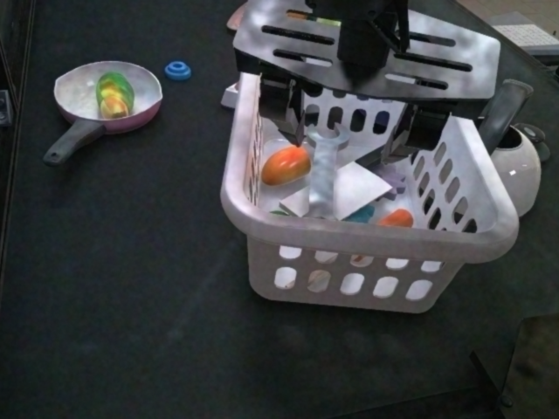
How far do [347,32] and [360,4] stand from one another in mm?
42

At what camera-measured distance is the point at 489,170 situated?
392 mm

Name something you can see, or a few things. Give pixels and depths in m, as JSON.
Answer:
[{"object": "white pan", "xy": [82, 103], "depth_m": 0.598}, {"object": "blue ring", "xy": [180, 70], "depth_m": 0.660}, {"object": "orange red food", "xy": [292, 169], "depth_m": 0.504}, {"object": "green yellow food", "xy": [107, 94], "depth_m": 0.558}]

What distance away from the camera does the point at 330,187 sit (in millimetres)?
475

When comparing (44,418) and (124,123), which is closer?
(44,418)

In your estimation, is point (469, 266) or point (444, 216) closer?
point (444, 216)

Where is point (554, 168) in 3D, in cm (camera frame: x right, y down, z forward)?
(31.2, -4.6, 60.3)

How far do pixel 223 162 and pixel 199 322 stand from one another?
20.3 centimetres

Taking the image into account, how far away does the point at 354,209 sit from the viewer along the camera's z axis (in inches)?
18.53

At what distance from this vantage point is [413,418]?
0.36 meters

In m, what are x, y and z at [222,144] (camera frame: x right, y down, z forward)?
(-0.063, -0.072, 0.572)

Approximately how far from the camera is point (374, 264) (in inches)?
14.64

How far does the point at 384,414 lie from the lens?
1.179 ft

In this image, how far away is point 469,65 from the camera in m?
0.30

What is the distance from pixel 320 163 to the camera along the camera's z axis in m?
0.50

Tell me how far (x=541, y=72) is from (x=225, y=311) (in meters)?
0.64

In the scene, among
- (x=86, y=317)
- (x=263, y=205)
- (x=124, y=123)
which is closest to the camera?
(x=86, y=317)

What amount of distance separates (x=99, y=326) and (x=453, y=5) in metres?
0.87
